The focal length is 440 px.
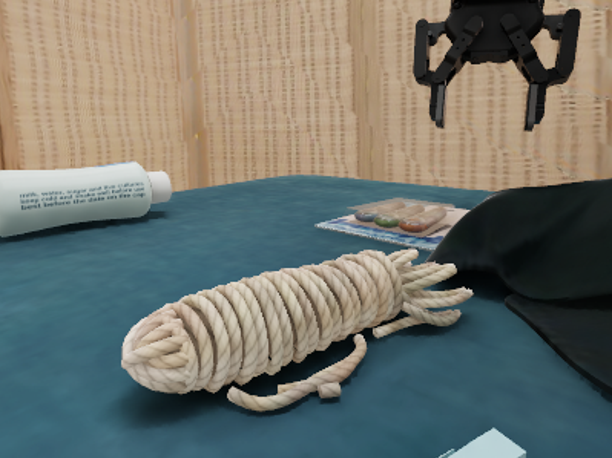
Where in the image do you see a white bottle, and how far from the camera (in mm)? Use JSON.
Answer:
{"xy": [29, 202], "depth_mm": 393}

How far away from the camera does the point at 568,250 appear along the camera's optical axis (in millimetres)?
259

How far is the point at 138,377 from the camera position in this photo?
161 millimetres

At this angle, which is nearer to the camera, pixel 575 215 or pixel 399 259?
pixel 399 259

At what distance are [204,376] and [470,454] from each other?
0.091 meters

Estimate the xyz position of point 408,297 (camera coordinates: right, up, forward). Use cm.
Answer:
(5.0, -3.2, 22.7)

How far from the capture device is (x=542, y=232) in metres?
0.277

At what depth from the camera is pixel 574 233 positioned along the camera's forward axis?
26.3 centimetres

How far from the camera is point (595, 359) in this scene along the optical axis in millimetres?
194

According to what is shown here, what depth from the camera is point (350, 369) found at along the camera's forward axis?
0.622 feet

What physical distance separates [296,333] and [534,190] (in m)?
0.202

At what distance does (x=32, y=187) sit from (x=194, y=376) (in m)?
0.333

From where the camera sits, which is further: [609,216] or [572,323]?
[609,216]

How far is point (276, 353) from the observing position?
0.584 ft

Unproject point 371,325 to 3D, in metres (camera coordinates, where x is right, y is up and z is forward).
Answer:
(0.031, -0.046, 0.227)

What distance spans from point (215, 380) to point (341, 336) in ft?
0.214

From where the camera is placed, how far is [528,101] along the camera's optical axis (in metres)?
0.381

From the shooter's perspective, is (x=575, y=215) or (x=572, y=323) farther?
(x=575, y=215)
